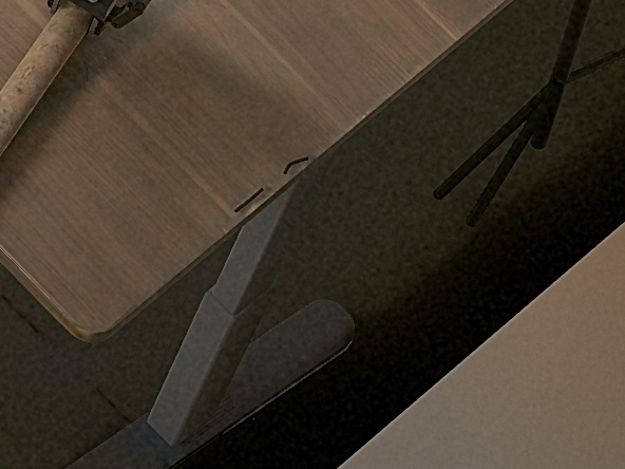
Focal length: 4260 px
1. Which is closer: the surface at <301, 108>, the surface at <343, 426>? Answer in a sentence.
The nearer one is the surface at <301, 108>.
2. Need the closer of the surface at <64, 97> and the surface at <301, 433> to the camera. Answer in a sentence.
That would be the surface at <64, 97>.
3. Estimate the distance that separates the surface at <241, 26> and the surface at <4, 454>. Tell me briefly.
Somewhere around 2.9 ft.
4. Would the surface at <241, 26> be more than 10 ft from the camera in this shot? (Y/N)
Y
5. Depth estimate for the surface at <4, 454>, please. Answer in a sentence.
It's 17.1 ft away.
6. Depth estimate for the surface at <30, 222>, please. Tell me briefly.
14.3 ft from the camera.
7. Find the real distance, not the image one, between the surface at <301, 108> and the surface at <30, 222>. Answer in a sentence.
It comes to 1.1 ft.
